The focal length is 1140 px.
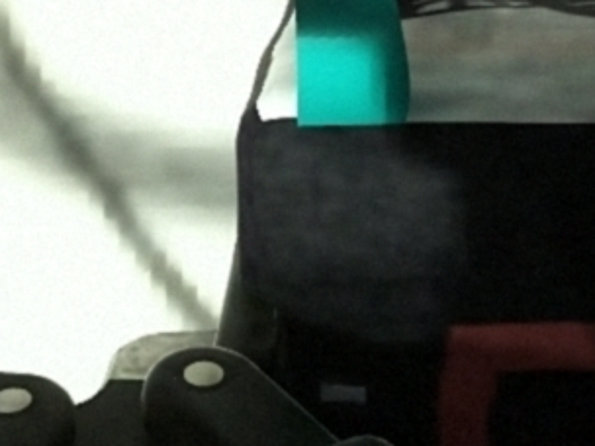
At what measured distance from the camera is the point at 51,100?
0.21 meters

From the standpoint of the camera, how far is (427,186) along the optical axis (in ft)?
0.41

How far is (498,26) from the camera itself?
6.09 inches

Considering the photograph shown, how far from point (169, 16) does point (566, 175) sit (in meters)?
0.10

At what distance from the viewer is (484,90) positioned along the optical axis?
0.421 ft

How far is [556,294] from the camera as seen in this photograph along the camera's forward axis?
0.13 metres

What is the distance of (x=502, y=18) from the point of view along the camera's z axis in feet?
0.52

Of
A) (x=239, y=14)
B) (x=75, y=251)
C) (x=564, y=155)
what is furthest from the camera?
(x=75, y=251)

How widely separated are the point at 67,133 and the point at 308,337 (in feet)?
0.30

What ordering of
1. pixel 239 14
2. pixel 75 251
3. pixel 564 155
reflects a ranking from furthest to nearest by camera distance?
pixel 75 251 → pixel 239 14 → pixel 564 155

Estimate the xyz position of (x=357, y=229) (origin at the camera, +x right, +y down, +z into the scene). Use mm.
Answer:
(7, 1, 128)

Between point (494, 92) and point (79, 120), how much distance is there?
0.10m

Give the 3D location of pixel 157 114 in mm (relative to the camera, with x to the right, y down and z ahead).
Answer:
(-26, -20, 207)

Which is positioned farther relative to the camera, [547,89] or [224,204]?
[224,204]

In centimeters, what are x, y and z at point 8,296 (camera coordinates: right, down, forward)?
(-5.7, 1.4, 22.4)

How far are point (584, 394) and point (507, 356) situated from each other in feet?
0.04

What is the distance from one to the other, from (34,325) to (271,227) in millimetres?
110

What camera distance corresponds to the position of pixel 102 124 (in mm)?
208

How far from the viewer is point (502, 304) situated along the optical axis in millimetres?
130

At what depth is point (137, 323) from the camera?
0.23m

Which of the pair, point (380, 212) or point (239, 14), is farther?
point (239, 14)

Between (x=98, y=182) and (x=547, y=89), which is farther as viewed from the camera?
(x=98, y=182)
